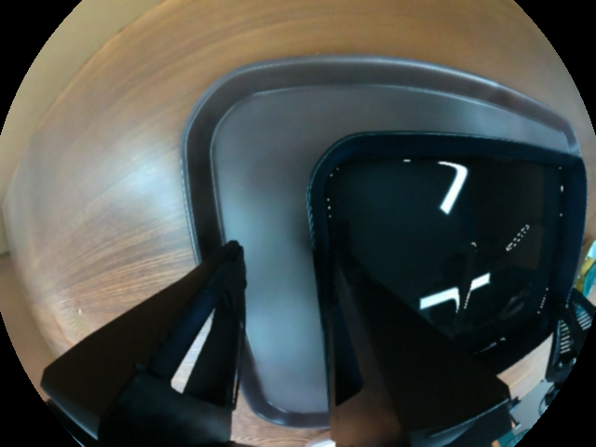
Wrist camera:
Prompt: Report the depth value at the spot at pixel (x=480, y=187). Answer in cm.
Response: Maybe 9.8 centimetres.

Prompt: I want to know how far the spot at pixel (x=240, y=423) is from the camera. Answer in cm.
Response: The spot at pixel (x=240, y=423) sits about 17.3 centimetres away.

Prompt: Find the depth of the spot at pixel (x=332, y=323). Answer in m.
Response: It's roughly 0.069 metres from the lens.

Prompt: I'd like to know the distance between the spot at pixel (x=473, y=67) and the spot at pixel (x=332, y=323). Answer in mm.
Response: It comes to 202 millimetres.

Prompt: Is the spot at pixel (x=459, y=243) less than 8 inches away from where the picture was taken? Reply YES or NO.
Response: YES

